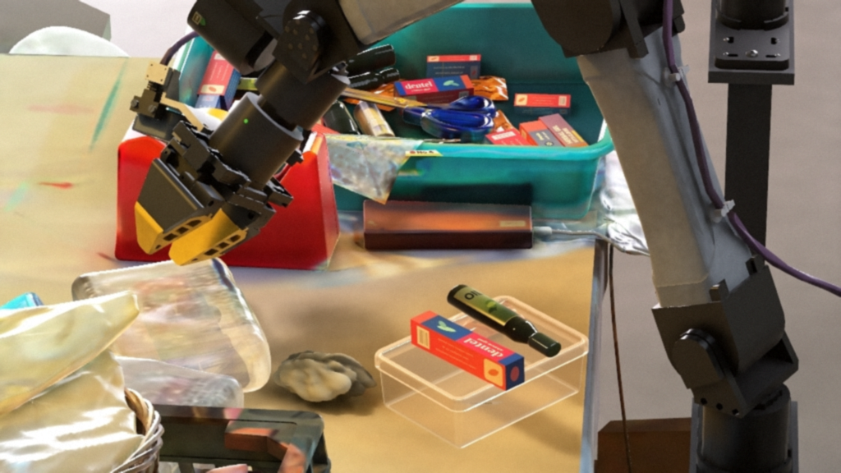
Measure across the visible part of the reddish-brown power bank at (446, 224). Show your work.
True size ≈ 14.2 cm
Edges: (364, 224), (531, 224)
Size in the image = 531 - 364 = 167 px
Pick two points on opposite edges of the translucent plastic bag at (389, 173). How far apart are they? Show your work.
True size ≈ 4.9 cm
Edges: (389, 195), (391, 137)
Size in the image = √((391 - 389)² + (195 - 137)²) = 58 px
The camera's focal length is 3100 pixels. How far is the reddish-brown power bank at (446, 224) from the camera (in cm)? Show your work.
Depth = focal length · true size / size in the image = 3100 · 14.2 / 167 = 263.6 cm
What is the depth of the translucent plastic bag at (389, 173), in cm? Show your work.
Depth = focal length · true size / size in the image = 3100 · 4.9 / 58 = 261.9 cm
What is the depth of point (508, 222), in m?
2.635
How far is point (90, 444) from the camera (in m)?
1.868
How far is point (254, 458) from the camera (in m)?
2.011
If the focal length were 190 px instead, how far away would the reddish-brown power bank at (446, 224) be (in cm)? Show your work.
Depth = focal length · true size / size in the image = 190 · 14.2 / 167 = 16.2 cm
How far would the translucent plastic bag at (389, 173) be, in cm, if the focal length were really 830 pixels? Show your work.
Depth = focal length · true size / size in the image = 830 · 4.9 / 58 = 70.1 cm
